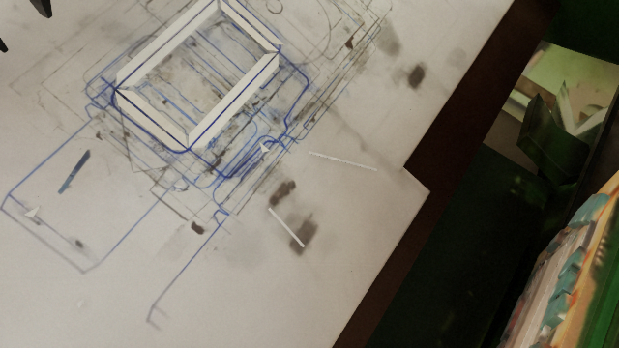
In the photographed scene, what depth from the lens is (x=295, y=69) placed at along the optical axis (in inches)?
22.04

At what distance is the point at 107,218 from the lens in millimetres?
443

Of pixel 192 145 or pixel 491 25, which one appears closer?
pixel 192 145

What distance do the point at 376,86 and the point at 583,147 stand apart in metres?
0.543

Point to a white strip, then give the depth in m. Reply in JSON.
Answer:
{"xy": [247, 25], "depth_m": 0.547}

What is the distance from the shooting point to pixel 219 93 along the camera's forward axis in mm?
516

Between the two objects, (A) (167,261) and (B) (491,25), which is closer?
(A) (167,261)

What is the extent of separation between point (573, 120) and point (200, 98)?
0.846m

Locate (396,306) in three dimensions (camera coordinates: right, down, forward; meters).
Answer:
(0.158, 0.243, 0.872)

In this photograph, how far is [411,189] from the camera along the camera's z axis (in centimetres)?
58.2

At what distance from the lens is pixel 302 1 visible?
0.587 m

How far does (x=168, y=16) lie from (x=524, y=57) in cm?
51.9

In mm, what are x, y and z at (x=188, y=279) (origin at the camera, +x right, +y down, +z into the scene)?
(-116, 101, 457)

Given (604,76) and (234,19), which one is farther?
(604,76)

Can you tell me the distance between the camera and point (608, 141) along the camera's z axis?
0.676 metres

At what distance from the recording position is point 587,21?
2.603 feet

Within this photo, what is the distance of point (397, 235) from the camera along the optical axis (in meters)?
0.559

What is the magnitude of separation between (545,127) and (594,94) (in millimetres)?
756
